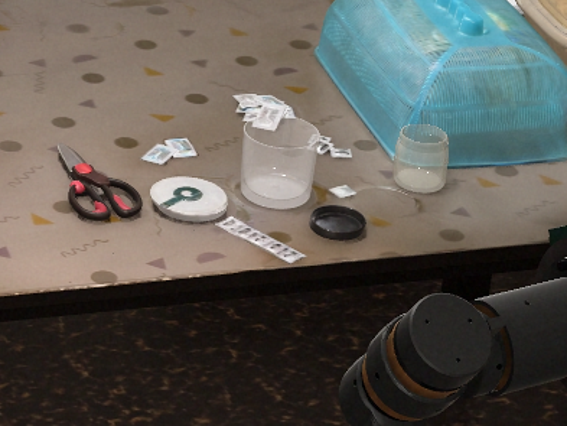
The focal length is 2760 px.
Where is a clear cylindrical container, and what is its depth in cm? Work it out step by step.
Position in the image: (273, 149)
Endpoints: (242, 156), (314, 166)
Size in the image = sqrt((314 - 242)^2 + (166 - 156)^2) = 73 px
Real size ≈ 9.3 cm
Depth = focal length * real size / size in the image = 2760 * 9.3 / 73 = 351.6 cm
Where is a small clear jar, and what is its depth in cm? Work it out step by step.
Position in the image: (432, 159)
Endpoints: (418, 191), (424, 124)
Size in the image = sqrt((424 - 418)^2 + (191 - 124)^2) = 67 px
Real size ≈ 9.4 cm
Depth = focal length * real size / size in the image = 2760 * 9.4 / 67 = 387.2 cm
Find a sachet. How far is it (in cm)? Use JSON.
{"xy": [159, 156], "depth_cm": 365.1}
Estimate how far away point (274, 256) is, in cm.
344.2
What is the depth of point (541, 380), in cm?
260.9
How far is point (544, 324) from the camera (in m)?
2.59
